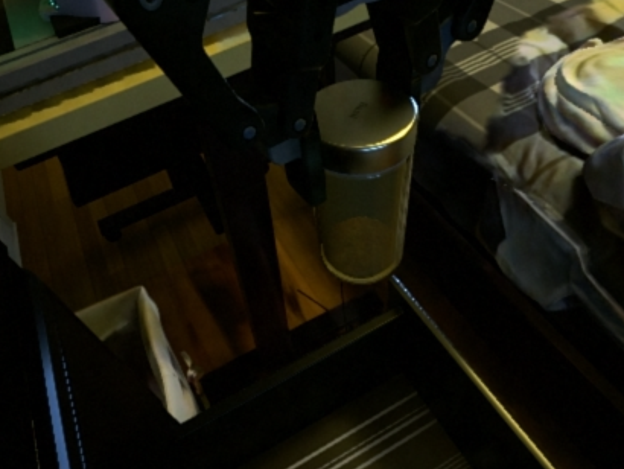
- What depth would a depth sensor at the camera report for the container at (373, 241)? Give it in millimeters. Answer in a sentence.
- The picture puts the container at (373, 241) at a depth of 204 mm.
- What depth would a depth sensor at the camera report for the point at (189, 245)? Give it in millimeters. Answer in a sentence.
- The picture puts the point at (189, 245) at a depth of 1537 mm.
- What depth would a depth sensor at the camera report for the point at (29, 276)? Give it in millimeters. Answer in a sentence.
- The picture puts the point at (29, 276) at a depth of 258 mm.
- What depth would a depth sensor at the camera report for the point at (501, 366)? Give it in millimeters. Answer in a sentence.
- The picture puts the point at (501, 366) at a depth of 1144 mm.
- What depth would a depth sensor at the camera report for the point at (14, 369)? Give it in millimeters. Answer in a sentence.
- The picture puts the point at (14, 369) at a depth of 183 mm.
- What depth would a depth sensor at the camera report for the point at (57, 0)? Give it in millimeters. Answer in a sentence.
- The picture puts the point at (57, 0) at a depth of 513 mm.
